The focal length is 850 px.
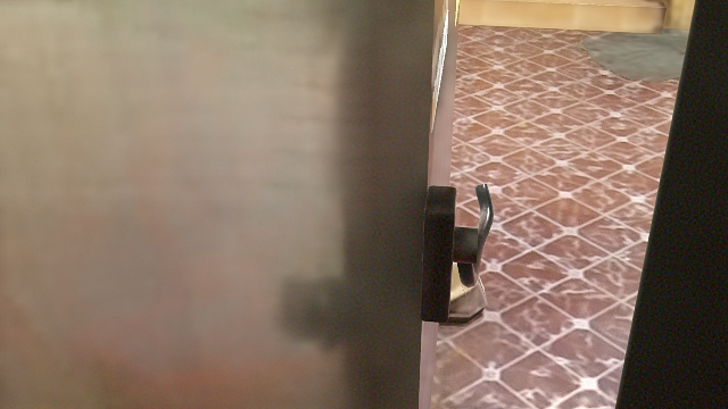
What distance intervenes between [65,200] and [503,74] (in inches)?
75.30

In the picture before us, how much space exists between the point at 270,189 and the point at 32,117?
18.9cm

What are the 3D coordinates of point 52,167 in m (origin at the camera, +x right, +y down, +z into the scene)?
(-0.245, -0.029, 0.673)

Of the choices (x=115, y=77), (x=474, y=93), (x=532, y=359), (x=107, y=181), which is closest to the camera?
(x=115, y=77)

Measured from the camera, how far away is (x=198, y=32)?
1.966 feet

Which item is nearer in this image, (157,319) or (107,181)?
(107,181)

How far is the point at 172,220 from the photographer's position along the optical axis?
68.3 centimetres

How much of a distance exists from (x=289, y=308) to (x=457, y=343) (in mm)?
744

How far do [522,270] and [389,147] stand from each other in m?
1.02

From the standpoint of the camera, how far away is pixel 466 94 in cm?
232.1

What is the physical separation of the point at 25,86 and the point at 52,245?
0.467 feet

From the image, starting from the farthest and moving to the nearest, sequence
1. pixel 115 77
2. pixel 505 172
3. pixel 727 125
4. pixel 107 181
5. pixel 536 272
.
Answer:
pixel 505 172 > pixel 536 272 > pixel 107 181 > pixel 115 77 > pixel 727 125

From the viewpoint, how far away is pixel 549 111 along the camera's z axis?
2.22 m

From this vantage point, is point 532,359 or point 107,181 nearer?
point 107,181

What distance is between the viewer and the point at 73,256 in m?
0.71

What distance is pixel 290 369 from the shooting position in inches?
29.30

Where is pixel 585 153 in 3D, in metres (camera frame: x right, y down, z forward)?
(0.521, -0.119, 2.010)

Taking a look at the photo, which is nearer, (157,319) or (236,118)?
(236,118)

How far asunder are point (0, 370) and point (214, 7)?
42.7cm

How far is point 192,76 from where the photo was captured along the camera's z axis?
0.62 metres

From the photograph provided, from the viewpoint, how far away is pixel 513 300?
151.1cm

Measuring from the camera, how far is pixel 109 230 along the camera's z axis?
2.283 ft

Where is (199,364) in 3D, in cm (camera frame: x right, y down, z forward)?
(-14.5, 14.1, 75.6)
